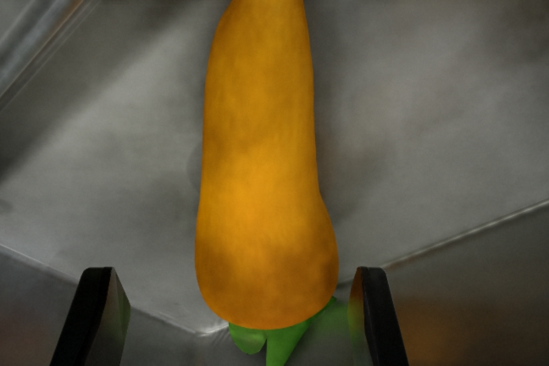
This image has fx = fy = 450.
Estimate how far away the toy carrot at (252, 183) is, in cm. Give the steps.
Real span ~ 2.9 cm
Endpoints: (201, 183), (318, 183)
Span in the image = 318 - 201 = 117 px
Depth = focal length * real span / span in the image = 450 * 2.9 / 117 = 11.2 cm
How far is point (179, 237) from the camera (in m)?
0.170
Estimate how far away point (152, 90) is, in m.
0.120
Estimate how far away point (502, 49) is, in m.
0.110
